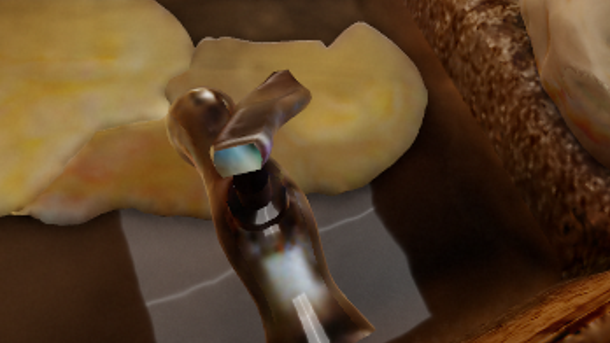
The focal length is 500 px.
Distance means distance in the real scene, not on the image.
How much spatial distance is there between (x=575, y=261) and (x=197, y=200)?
23.4 centimetres

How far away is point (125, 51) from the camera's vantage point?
353mm

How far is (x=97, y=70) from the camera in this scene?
0.346 metres

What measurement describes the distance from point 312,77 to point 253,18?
0.078 metres

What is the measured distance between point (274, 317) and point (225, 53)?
0.877 ft

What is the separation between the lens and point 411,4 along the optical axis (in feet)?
1.255

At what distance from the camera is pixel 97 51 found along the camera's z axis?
35.3 cm

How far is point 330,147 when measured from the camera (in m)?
0.327

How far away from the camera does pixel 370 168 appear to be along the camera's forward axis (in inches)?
12.79

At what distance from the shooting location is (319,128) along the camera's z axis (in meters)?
0.330

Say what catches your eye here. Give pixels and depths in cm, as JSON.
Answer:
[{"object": "yellow cloth", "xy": [4, 77], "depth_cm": 34.3}, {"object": "metal tap lever", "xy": [248, 149], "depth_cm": 10.3}]

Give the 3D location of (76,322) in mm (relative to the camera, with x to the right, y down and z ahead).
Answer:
(-119, 79, 300)

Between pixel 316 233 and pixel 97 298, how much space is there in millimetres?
218

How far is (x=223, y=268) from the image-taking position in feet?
1.017

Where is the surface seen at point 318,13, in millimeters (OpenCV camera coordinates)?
(12, -127, 387)
